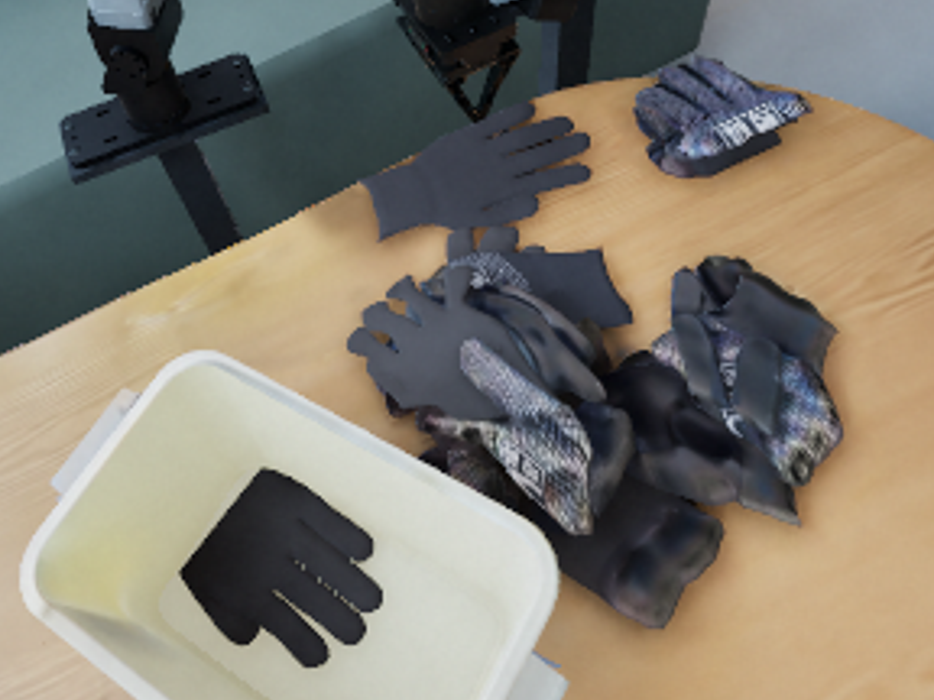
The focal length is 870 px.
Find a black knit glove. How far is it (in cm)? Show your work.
Pixel: (251, 536)
Endpoints: (217, 524), (362, 635)
Size in the image = sqrt((362 - 217)**2 + (635 - 524)**2) = 183 px
Actual size ~ 13.3 cm
Depth = focal length * actual size / size in the image = 870 * 13.3 / 183 = 63.2 cm
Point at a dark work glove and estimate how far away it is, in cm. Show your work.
Pixel: (481, 179)
Endpoints: (379, 224), (585, 133)
Size in the image = sqrt((585 - 379)**2 + (224 - 133)**2) = 225 px
Actual size ~ 20.6 cm
Depth = focal length * actual size / size in the image = 870 * 20.6 / 225 = 79.7 cm
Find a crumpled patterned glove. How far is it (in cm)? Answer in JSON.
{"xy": [776, 384], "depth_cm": 61.7}
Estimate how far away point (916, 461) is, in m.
0.604
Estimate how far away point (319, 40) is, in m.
1.170
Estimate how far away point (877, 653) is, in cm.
54.8
